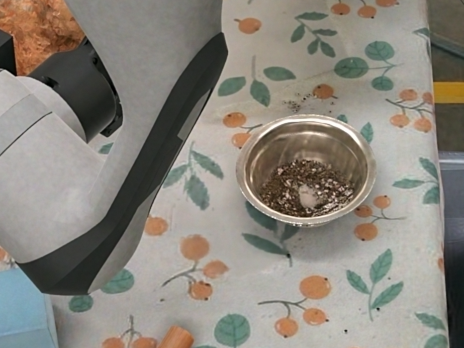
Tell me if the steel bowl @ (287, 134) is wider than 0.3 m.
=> no
